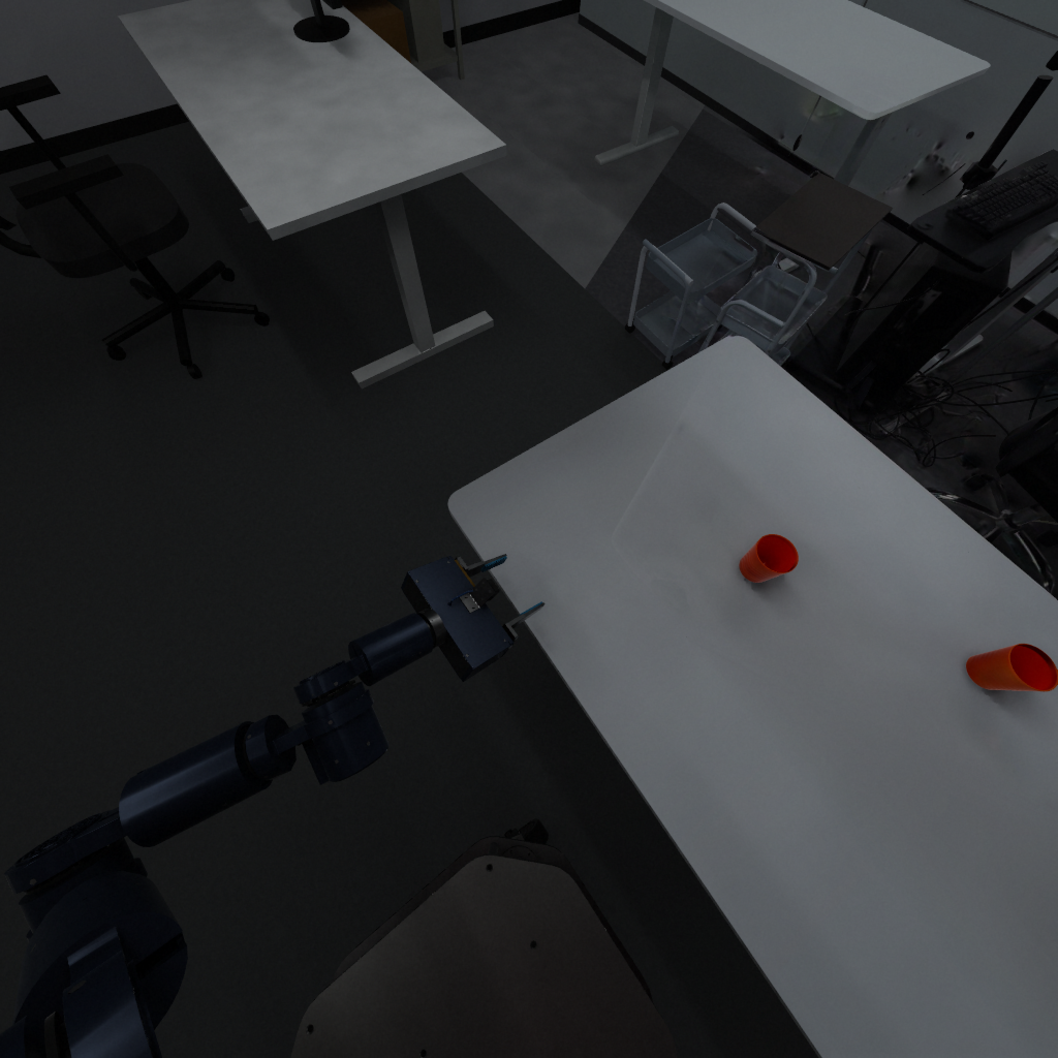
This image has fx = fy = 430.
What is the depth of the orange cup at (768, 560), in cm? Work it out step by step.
Actual size: about 6.8 cm
Opposite edges: (760, 538), (774, 577)
Apparent size = sqrt((774 - 760)^2 + (577 - 538)^2) = 41 px
Distance from the camera = focal length * actual size / apparent size = 430 * 6.8 / 41 = 71.3 cm
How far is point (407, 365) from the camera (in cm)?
183.9
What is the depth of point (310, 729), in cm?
44.6
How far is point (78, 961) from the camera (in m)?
0.272
